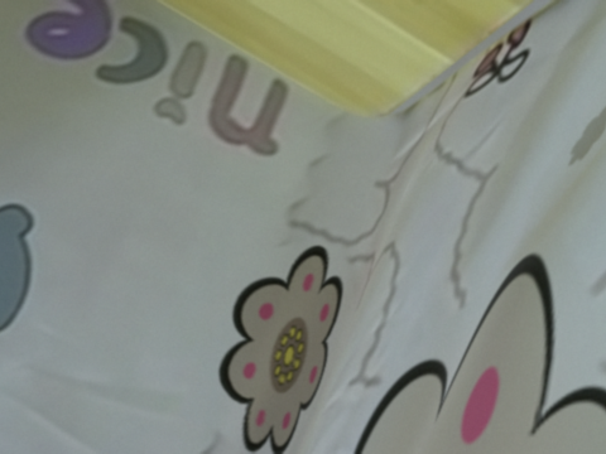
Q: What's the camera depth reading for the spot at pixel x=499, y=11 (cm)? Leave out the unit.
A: 53.7
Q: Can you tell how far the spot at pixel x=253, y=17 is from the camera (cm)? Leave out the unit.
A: 64.5
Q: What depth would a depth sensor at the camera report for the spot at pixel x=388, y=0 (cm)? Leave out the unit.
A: 56.9
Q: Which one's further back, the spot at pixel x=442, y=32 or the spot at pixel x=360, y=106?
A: spot at pixel x=360, y=106
